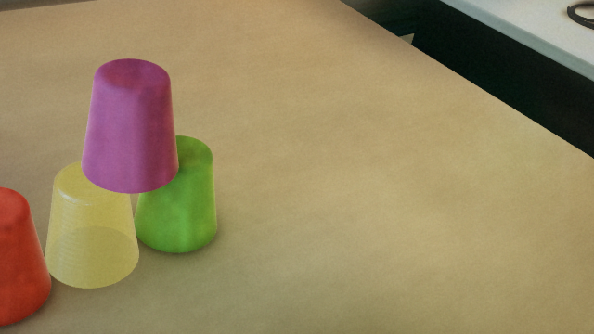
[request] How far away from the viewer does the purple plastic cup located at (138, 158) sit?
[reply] The photo places the purple plastic cup located at (138, 158) at a depth of 18.8 in.
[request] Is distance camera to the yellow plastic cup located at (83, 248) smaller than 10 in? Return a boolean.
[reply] False
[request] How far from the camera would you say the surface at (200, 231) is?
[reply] The distance from the camera to the surface at (200, 231) is 22.2 in.
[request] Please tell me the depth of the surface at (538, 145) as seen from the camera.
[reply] The surface at (538, 145) is at a depth of 32.8 in.
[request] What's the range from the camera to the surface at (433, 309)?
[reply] The photo places the surface at (433, 309) at a depth of 22.1 in.
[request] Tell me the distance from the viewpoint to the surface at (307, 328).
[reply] The camera sees the surface at (307, 328) at a depth of 20.5 in.
